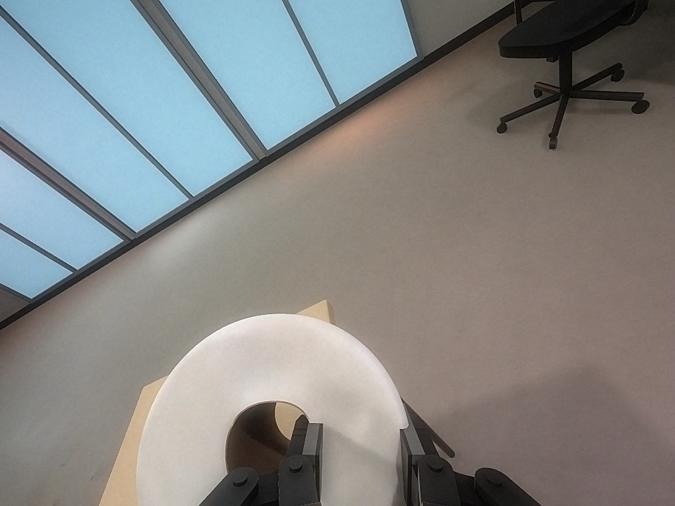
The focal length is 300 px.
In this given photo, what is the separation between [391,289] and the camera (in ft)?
4.67

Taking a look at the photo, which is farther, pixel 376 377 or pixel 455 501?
pixel 376 377

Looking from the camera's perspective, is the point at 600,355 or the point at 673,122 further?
the point at 673,122

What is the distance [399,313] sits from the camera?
131.2 centimetres

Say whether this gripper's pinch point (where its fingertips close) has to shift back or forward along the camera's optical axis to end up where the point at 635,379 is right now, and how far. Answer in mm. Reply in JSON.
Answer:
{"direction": "forward", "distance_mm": 666}

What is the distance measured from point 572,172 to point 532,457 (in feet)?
3.96

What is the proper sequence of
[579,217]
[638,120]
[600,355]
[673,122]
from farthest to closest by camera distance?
1. [638,120]
2. [673,122]
3. [579,217]
4. [600,355]

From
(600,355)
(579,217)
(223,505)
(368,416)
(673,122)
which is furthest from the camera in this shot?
(673,122)

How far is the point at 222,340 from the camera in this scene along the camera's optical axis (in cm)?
14.2

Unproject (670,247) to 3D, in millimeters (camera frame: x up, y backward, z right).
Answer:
(18, -978, 1093)

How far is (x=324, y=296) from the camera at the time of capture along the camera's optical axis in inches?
63.55

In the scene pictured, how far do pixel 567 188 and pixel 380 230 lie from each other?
89.3 cm

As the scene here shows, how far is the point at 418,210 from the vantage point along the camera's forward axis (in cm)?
170.8

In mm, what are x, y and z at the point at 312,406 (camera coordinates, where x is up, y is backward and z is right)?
(-69, -135, -11)

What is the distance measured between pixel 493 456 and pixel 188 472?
1.01 m

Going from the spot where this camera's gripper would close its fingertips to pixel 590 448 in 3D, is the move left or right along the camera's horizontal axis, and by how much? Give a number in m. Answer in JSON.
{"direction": "right", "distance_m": 0.641}

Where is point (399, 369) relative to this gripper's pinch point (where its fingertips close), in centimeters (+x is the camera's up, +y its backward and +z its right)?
(-36.3, -100.3, 22.8)

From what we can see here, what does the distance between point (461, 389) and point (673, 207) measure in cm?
99.6

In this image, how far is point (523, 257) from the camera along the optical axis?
47.40 inches

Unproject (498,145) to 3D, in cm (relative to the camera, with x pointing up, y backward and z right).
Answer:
(63.4, -175.0, 94.4)

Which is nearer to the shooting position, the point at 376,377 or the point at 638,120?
the point at 376,377

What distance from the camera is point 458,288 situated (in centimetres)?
125.5

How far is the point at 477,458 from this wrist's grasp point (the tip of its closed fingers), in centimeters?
96.3

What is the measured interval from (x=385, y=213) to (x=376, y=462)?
176.9cm

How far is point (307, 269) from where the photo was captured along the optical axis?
1852 millimetres

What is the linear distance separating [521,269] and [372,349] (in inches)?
26.67

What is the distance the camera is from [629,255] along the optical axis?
1.02 meters
